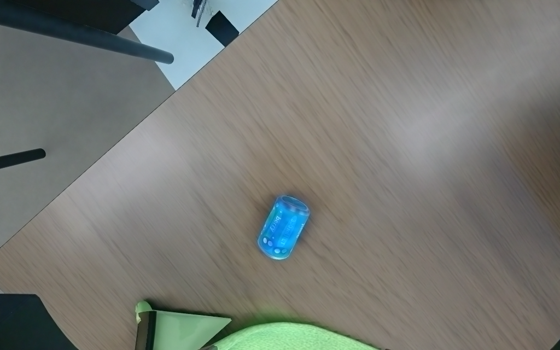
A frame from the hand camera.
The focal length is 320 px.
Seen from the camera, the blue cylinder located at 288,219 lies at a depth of 183 millimetres.
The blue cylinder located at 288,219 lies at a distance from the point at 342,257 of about 55 millimetres.
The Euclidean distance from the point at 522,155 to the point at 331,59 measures 127 millimetres.
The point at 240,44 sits 183 millimetres from the camera.
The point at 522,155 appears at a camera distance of 189 millimetres.
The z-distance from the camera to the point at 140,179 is 207 millimetres.
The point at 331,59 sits 182 millimetres from the camera.
